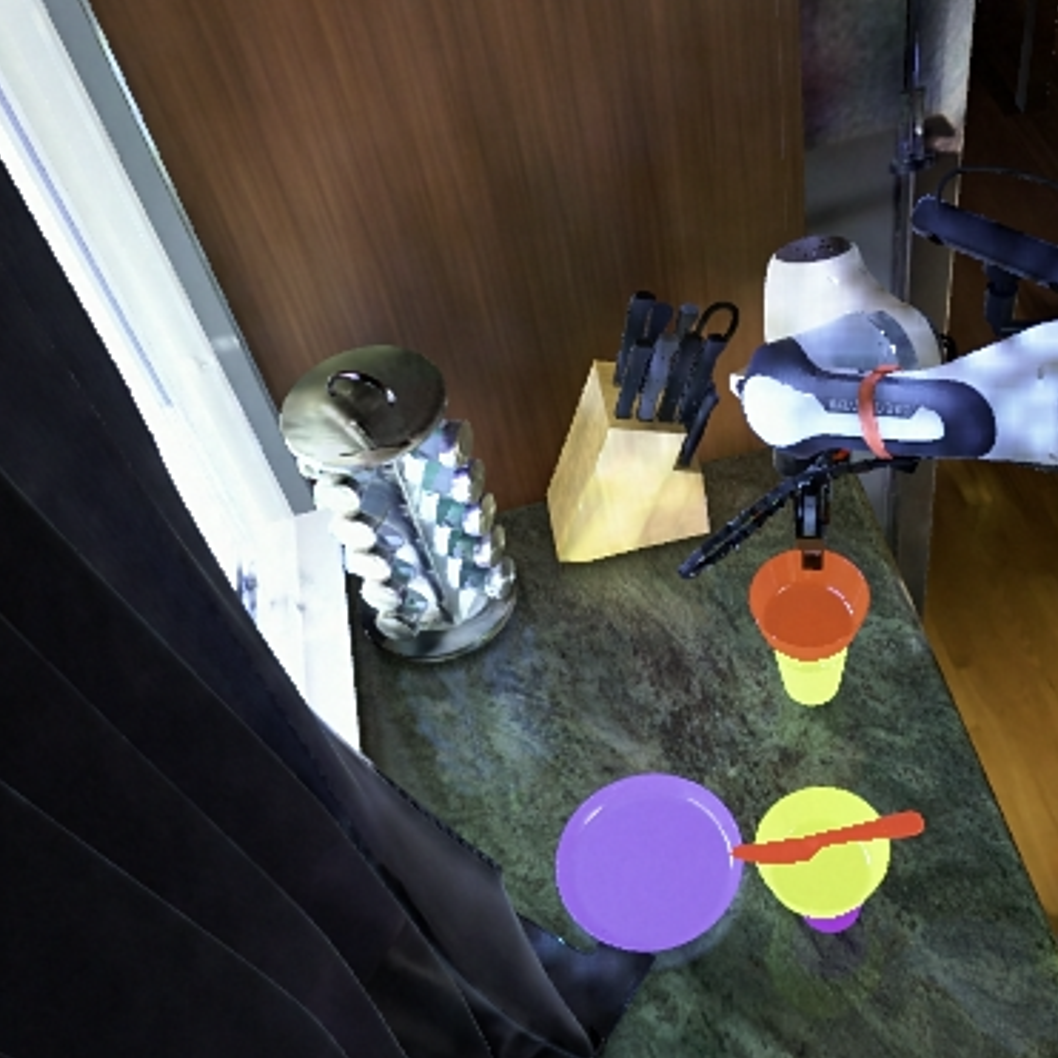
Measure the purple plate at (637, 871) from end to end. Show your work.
True size ≈ 18.2 cm
Edge pixels: (584, 928), (715, 797)
Size in the image = √((715 − 584)² + (928 − 797)²) = 185 px
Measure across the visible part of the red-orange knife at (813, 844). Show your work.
True size ≈ 16.5 cm
Edge pixels: (741, 859), (923, 822)
Size in the image = √((923 − 741)² + (859 − 822)²) = 186 px
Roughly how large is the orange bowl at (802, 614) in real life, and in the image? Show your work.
True size ≈ 11.9 cm
Edge pixels: (750, 605), (869, 605)
Size in the image = 869 − 750 = 119 px
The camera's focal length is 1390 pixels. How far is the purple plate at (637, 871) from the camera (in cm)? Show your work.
Distance = focal length × true size / size in the image = 1390 × 18.2 / 185 = 136.7 cm
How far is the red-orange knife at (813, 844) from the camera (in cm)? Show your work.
Distance = focal length × true size / size in the image = 1390 × 16.5 / 186 = 123.3 cm
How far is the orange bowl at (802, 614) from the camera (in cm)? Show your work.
Distance = focal length × true size / size in the image = 1390 × 11.9 / 119 = 139.0 cm
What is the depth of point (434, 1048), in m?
1.058
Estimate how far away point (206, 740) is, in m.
0.694
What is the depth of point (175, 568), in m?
0.743
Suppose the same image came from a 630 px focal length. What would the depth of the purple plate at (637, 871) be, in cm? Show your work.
Distance = focal length × true size / size in the image = 630 × 18.2 / 185 = 62.0 cm
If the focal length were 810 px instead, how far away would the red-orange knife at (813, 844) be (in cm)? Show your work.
Distance = focal length × true size / size in the image = 810 × 16.5 / 186 = 71.9 cm
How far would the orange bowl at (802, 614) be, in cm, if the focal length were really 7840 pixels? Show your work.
Distance = focal length × true size / size in the image = 7840 × 11.9 / 119 = 784.0 cm
